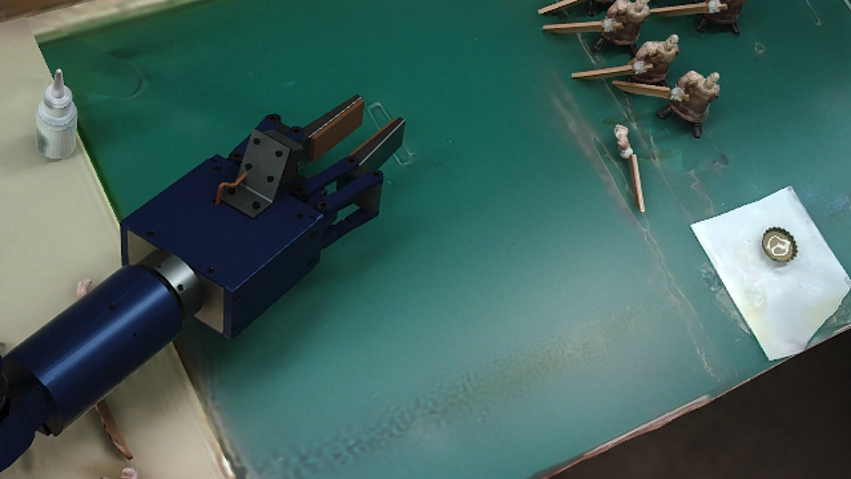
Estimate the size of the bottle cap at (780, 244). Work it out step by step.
Real size: about 2.7 cm
Opposite edges: (780, 226), (780, 262)
Apparent size = 262 - 226 = 36 px
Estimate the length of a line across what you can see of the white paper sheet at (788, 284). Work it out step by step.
Real size: about 10.4 cm
Opposite edges: (742, 206), (815, 331)
Apparent size = sqrt((815 - 742)^2 + (331 - 206)^2) = 145 px
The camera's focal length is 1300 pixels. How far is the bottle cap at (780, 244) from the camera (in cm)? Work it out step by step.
Depth = focal length * real size / apparent size = 1300 * 2.7 / 36 = 97.5 cm
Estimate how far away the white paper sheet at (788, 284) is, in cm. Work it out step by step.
Depth = focal length * real size / apparent size = 1300 * 10.4 / 145 = 93.2 cm
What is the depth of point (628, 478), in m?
1.652
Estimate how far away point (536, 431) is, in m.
0.831
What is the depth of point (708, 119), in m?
0.982
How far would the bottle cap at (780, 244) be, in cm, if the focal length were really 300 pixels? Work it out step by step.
Depth = focal length * real size / apparent size = 300 * 2.7 / 36 = 22.5 cm
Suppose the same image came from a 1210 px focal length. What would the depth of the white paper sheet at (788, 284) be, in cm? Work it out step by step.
Depth = focal length * real size / apparent size = 1210 * 10.4 / 145 = 86.8 cm
